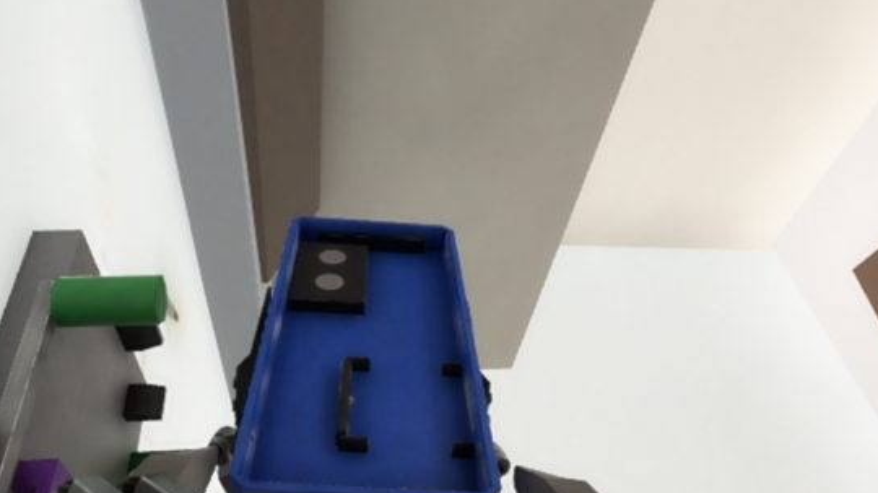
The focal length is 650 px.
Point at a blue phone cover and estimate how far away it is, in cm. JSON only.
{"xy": [373, 316], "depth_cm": 29.2}
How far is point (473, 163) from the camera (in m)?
0.777
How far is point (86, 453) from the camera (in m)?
0.271
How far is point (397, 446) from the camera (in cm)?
23.0
